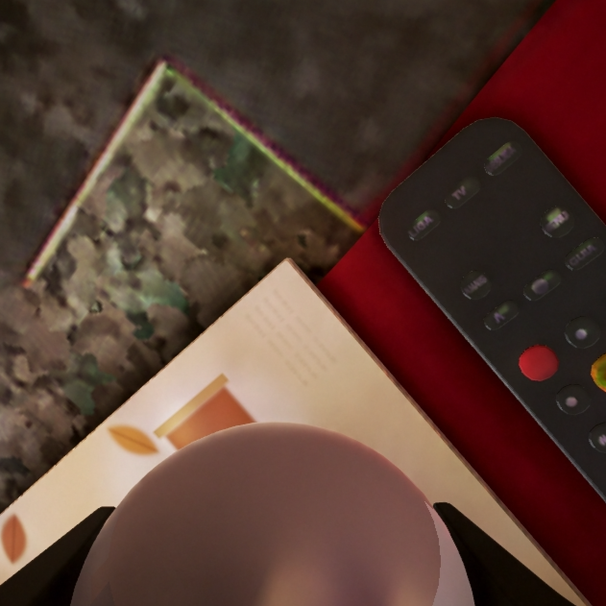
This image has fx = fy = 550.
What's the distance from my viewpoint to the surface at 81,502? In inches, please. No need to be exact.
It's about 7 inches away.
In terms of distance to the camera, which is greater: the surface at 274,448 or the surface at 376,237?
The surface at 376,237 lies farther out.
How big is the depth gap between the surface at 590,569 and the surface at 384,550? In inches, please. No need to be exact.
Looks like 4 inches.
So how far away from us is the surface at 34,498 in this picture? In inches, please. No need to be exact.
Maybe 7 inches.
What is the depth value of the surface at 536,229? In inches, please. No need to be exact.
5 inches.
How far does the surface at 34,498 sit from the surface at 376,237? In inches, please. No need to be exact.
~5 inches
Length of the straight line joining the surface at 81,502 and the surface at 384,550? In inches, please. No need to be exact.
Roughly 5 inches in a straight line.
